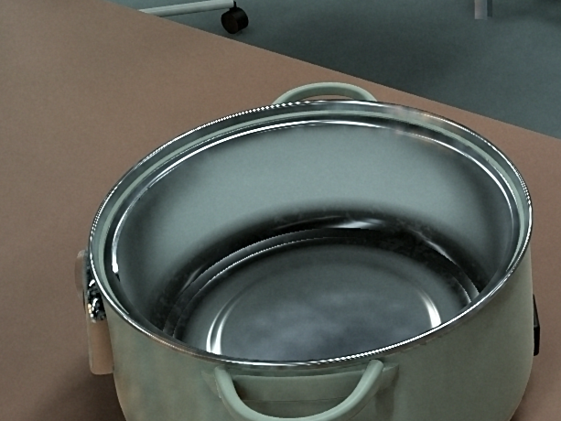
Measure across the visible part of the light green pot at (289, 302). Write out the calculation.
True size ≈ 24.5 cm
Edges: (74, 274), (531, 274)
Size in pixels = 531 − 74 = 457 px
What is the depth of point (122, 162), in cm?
88.1
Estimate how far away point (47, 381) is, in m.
0.671
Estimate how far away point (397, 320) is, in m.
0.645
